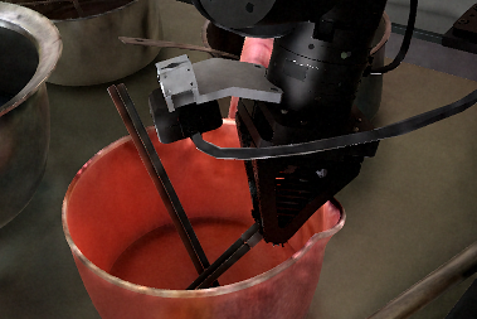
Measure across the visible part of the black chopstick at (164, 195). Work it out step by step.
Actual size: about 16.0 cm
Edges: (110, 86), (202, 273)
Apparent size = sqrt((202 - 110)^2 + (273 - 86)^2) = 208 px
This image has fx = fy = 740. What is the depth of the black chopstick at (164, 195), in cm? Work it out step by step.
Distance = focal length * actual size / apparent size = 740 * 16.0 / 208 = 56.9 cm
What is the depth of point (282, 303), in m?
0.463
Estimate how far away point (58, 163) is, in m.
0.728
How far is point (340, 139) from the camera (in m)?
0.376
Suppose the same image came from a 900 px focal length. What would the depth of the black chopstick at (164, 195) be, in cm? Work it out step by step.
Distance = focal length * actual size / apparent size = 900 * 16.0 / 208 = 69.2 cm
